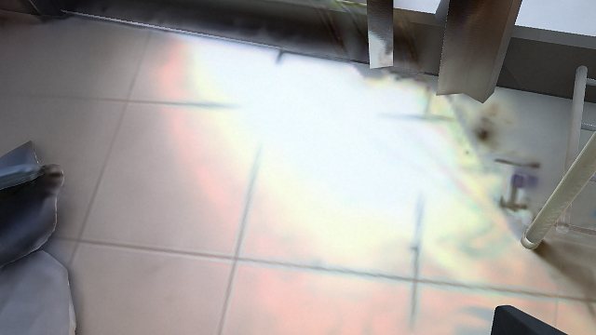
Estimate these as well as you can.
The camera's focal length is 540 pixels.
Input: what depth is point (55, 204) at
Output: 985 mm.
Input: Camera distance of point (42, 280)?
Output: 933 mm.
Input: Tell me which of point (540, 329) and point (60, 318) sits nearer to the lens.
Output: Point (540, 329).
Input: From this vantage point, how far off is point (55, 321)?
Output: 875 mm.
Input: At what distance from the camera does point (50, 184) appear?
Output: 967 mm.
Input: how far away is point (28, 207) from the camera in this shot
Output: 973 mm.
